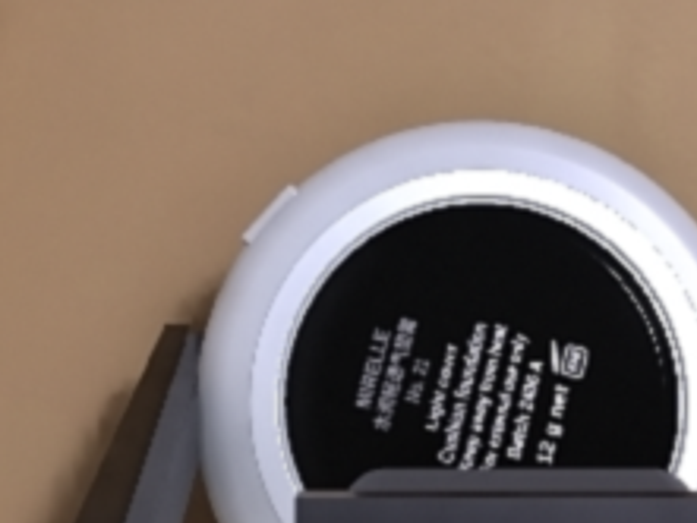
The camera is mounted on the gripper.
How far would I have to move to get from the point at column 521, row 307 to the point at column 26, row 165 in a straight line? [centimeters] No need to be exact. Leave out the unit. 10
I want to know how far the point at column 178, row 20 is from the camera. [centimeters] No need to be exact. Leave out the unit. 24
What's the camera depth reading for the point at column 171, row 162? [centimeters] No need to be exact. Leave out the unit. 24
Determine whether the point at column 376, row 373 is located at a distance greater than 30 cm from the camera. no
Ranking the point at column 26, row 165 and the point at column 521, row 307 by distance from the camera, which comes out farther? point at column 26, row 165
